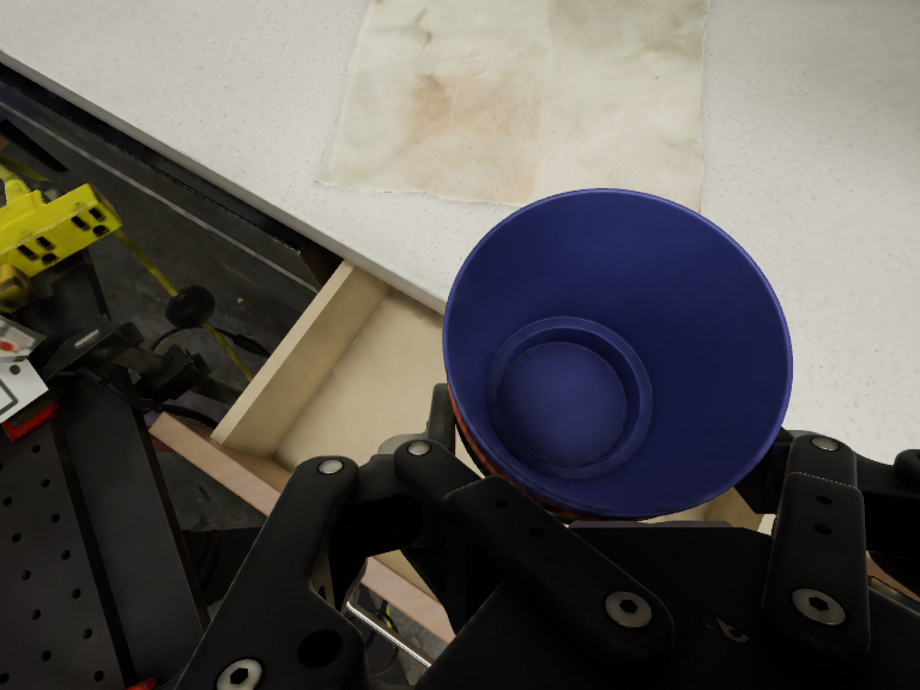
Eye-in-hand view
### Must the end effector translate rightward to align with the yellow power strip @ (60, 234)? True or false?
false

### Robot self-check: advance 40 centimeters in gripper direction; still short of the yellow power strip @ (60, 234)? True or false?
false

